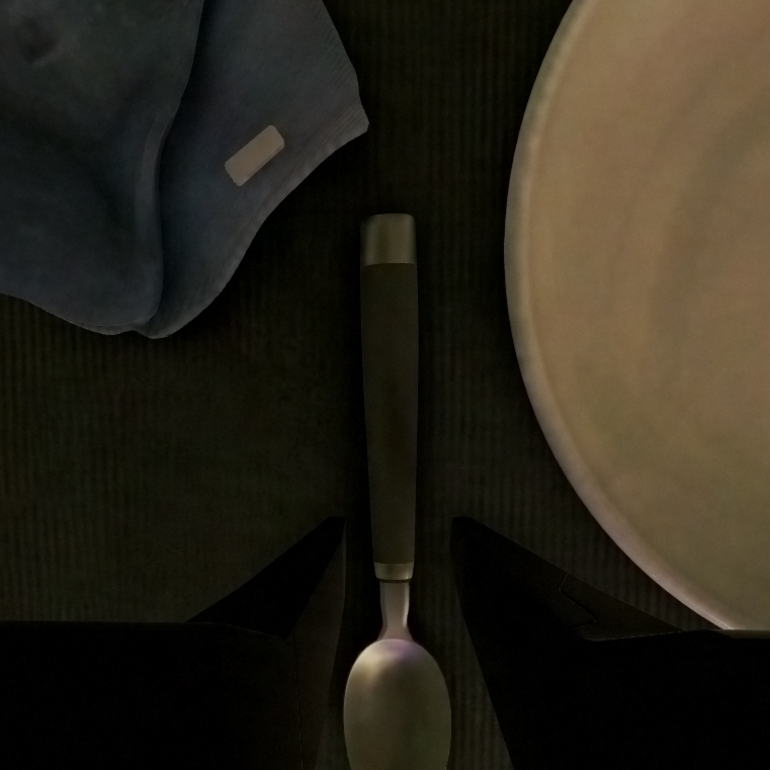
What's the approach-axis offset to the point at [769, 222] from the fingertips?

2.7 centimeters

need to line up on the point at [769, 222], how much each way

9.0 centimeters right / 7.4 centimeters up

